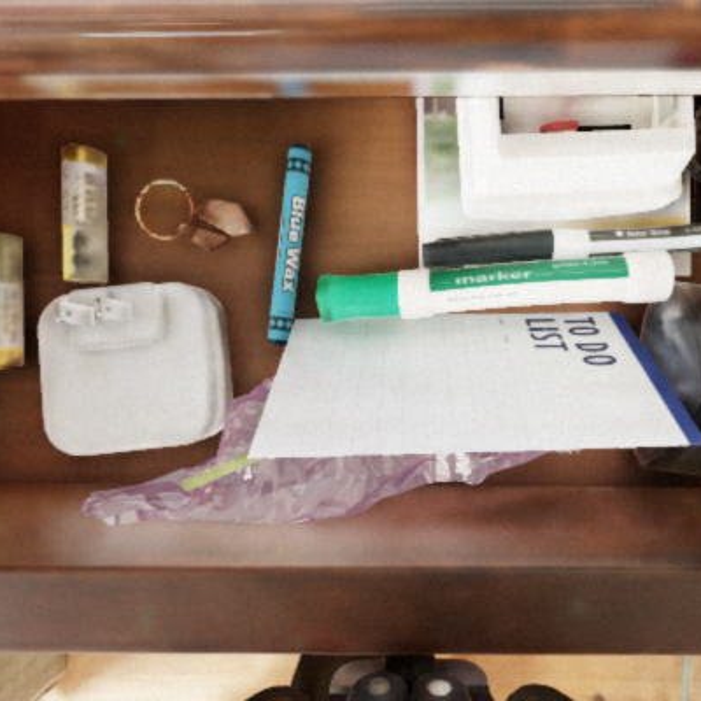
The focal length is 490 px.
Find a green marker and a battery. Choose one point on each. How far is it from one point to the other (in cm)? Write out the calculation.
Green marker: pixel (647, 270), depth ≈ 16.4 cm
Battery: pixel (88, 212), depth ≈ 18.0 cm
Offset across the image ≈ 19.8 cm
Depth offset = 18.0 − 16.4 = 1.6 cm
Total distance = √(offset across the image² + depth offset²) = √(19.8² + 1.6²) = 19.9 cm
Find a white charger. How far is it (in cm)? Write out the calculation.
Pixel: (167, 382)
Edges: (126, 284), (142, 448)
Span in pixels = √((142 − 126)² + (448 − 284)²) = 165 px
True span ≈ 5.7 cm
Depth = focal length × true span / span in pixels = 490 × 5.7 / 165 = 16.9 cm
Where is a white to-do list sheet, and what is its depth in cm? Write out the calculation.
Pixel: (600, 368)
Edges: (271, 388), (663, 377)
Span in pixels = √((663 − 271)² + (388 − 377)²) = 392 px
True span ≈ 12.5 cm
Depth = focal length × true span / span in pixels = 490 × 12.5 / 392 = 15.6 cm
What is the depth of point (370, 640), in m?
0.11
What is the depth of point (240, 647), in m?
0.11
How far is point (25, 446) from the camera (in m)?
0.19
